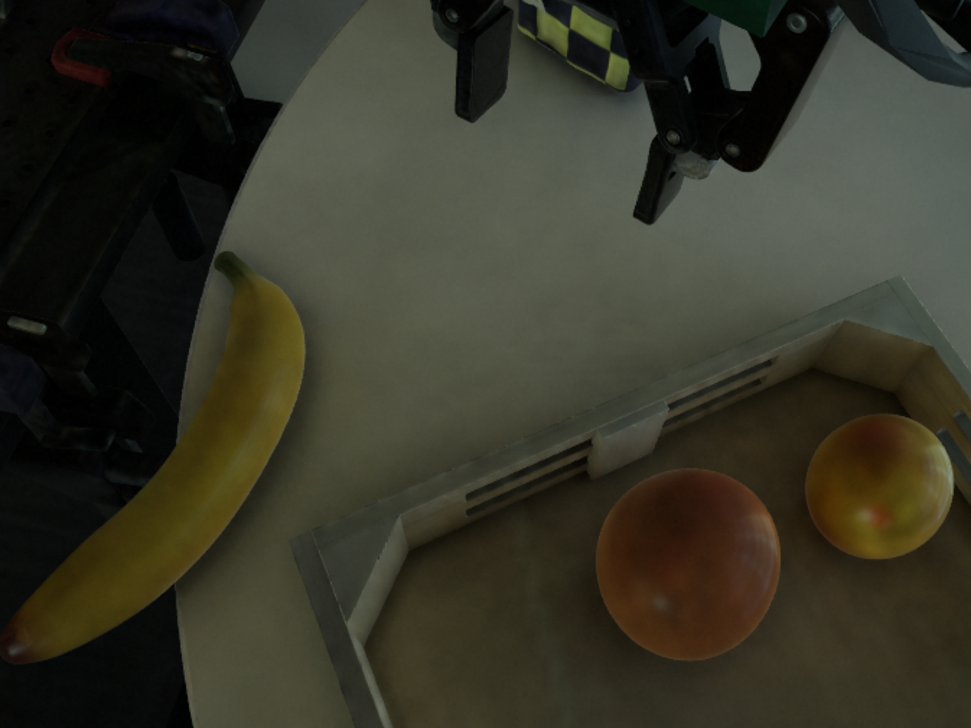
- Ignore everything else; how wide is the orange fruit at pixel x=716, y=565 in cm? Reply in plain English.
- Something like 6.8 cm.
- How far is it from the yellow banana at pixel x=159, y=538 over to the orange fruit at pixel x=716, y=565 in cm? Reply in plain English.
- roughly 20.9 cm
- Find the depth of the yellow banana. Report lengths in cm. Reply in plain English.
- The yellow banana sits about 38.1 cm away.
